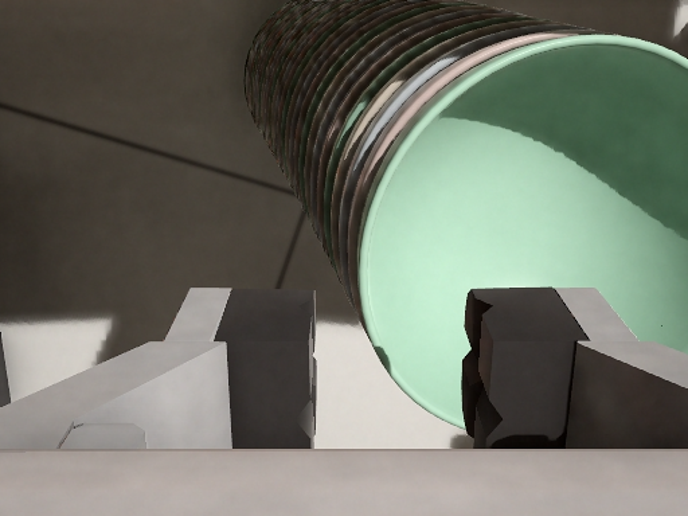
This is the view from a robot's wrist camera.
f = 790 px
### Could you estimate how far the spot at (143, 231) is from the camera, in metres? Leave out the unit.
0.38

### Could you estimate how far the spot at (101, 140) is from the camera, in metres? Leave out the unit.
0.36

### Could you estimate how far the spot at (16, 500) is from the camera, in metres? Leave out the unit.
0.04

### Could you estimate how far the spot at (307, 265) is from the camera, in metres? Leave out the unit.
0.40

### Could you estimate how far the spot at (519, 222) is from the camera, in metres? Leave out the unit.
0.17

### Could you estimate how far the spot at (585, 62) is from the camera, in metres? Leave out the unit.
0.14

